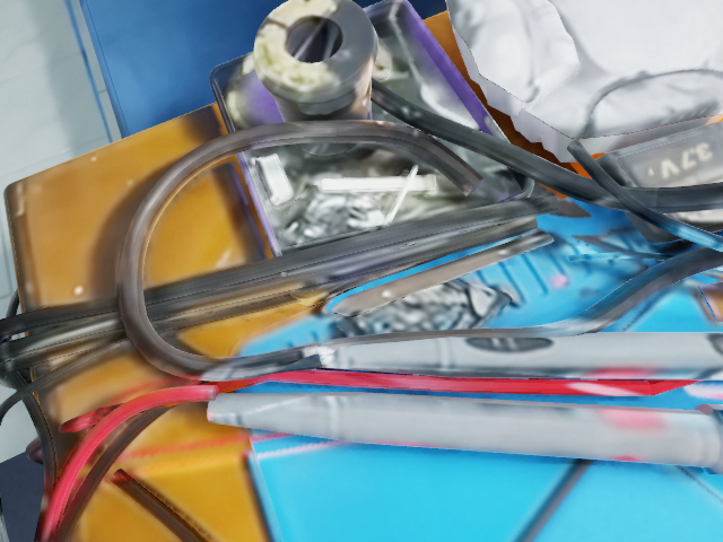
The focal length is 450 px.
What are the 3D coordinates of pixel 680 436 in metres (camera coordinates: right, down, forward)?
(0.062, 0.032, 0.088)

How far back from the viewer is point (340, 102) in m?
0.113

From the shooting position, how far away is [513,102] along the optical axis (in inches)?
4.61

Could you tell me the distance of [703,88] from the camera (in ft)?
0.348

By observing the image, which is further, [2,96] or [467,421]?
[2,96]

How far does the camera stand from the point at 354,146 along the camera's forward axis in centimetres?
13.4

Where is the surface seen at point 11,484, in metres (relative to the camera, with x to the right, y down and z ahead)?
(-0.324, 0.198, 0.420)

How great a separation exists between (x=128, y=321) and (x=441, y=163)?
85mm

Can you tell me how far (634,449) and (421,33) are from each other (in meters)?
0.131

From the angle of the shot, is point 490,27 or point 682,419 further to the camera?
point 490,27

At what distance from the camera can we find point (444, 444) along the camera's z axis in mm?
94

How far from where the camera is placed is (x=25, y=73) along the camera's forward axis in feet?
3.318

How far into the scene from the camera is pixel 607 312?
100 mm

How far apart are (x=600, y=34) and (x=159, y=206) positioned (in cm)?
11.8

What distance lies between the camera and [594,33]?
0.369 feet

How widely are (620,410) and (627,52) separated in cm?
8.4

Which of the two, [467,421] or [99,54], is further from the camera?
[99,54]

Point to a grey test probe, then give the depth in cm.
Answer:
(617, 356), 9.6 cm
